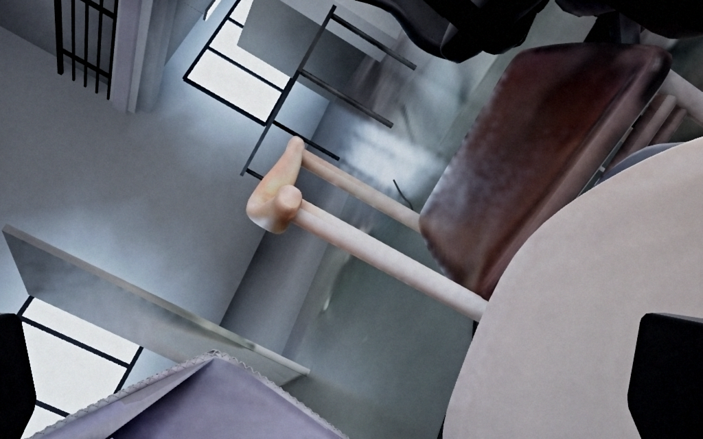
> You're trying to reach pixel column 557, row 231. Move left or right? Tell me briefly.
Hmm, right.
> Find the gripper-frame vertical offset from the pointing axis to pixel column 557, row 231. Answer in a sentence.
The TCP, moving up or down in the gripper's frame to center on pixel column 557, row 231, needs to go 10.8 centimeters down.
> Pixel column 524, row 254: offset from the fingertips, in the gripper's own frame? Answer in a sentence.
Move 15.1 centimeters right, 13.7 centimeters down and 38.6 centimeters forward.
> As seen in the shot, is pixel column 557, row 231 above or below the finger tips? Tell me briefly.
In the shot, pixel column 557, row 231 is above the finger tips.
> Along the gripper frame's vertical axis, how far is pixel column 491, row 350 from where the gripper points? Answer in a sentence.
The up/down offset of pixel column 491, row 350 from the tool axis, in the gripper frame, is 19.8 centimeters down.
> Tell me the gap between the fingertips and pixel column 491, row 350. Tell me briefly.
About 40.3 centimeters from pixel column 491, row 350.
